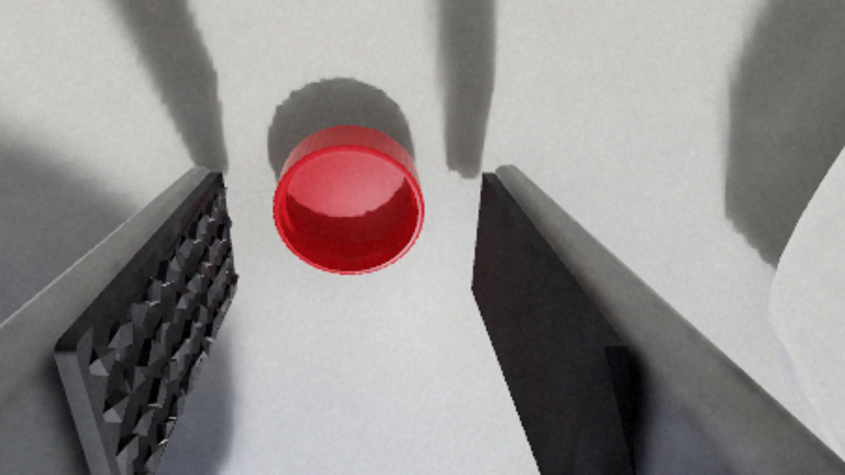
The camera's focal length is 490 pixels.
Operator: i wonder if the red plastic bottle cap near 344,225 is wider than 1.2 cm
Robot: Yes.
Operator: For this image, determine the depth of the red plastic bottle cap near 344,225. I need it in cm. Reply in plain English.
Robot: Seen from the camera, the red plastic bottle cap near 344,225 lies at a depth of 11.1 cm.
